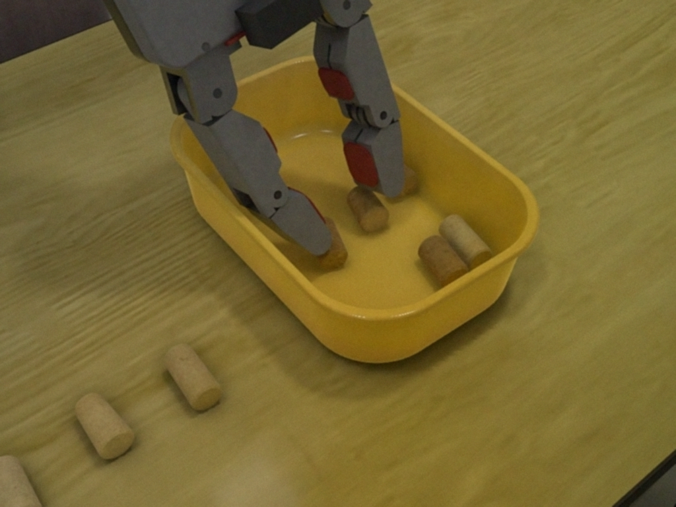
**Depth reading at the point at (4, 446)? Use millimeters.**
531mm.

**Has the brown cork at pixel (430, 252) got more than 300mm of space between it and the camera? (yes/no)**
Yes.

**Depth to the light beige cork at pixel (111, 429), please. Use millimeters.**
514mm.

